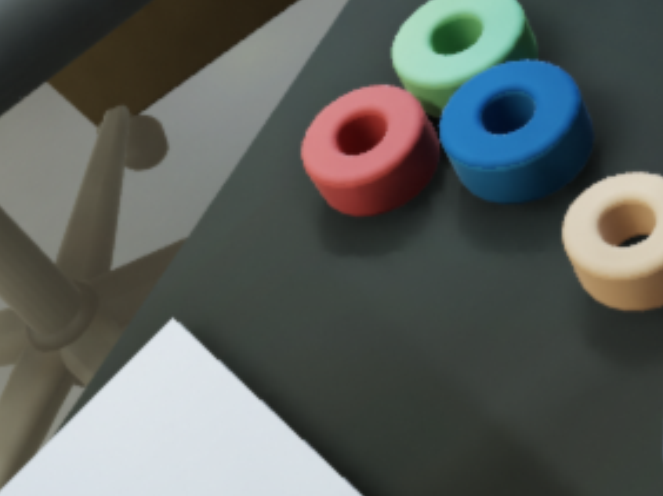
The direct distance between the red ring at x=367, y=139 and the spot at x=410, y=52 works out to one inch.
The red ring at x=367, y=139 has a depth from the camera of thirteen inches.
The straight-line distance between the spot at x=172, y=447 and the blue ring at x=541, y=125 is five inches.
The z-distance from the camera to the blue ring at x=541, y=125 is eleven inches.
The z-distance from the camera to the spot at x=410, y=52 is thirteen inches.
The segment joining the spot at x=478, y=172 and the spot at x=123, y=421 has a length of four inches.
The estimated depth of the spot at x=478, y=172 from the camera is eleven inches.
